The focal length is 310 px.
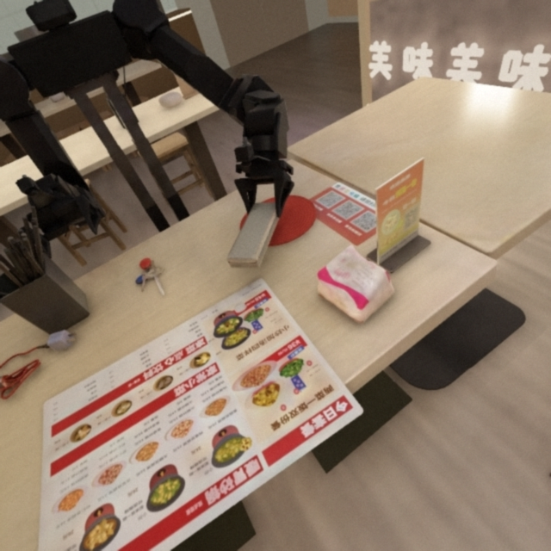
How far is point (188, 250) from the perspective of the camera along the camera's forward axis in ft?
2.365

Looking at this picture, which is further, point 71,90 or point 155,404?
point 71,90

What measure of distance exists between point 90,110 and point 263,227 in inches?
31.80

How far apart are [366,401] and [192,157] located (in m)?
1.853

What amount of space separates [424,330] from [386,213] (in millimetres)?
185

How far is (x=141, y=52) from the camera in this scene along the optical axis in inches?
35.19

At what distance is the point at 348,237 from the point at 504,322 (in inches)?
37.06

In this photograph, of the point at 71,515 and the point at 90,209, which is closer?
the point at 71,515

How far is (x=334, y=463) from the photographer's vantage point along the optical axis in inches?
39.61

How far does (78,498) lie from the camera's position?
411 millimetres

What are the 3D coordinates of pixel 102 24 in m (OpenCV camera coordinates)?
(-0.442, -0.642, 0.804)

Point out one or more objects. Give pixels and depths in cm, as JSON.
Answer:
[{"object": "red charging cable", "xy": [6, 380], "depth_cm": 56.2}, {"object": "orange table sign", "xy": [405, 200], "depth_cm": 49.5}, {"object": "grey glasses case", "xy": [262, 223], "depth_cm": 60.0}, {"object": "white tissue pack", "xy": [357, 295], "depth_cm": 45.9}, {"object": "red qr code sticker", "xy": [335, 206], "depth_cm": 69.7}]

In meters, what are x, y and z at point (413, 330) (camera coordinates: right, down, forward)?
(0.200, 0.079, 0.456)

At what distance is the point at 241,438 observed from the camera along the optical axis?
41.2 cm

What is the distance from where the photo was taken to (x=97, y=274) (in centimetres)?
74.8

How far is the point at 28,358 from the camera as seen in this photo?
2.009ft

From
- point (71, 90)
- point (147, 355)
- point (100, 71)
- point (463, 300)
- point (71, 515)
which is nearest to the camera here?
point (71, 515)

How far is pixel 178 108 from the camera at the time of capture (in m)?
1.517
